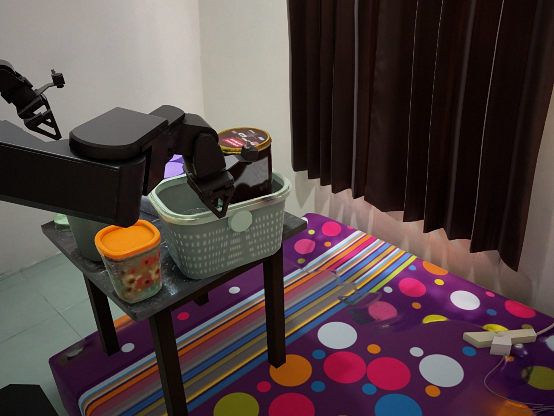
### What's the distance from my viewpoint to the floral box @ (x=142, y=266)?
40.5 inches

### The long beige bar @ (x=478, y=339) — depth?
61.9 inches

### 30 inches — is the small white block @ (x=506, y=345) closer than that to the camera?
no

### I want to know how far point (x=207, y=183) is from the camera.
37.3 inches

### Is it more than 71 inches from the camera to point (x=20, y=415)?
no

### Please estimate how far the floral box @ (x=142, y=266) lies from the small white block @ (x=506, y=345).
43.3 inches

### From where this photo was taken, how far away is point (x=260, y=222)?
44.5 inches

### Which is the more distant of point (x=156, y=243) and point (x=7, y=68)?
point (x=7, y=68)

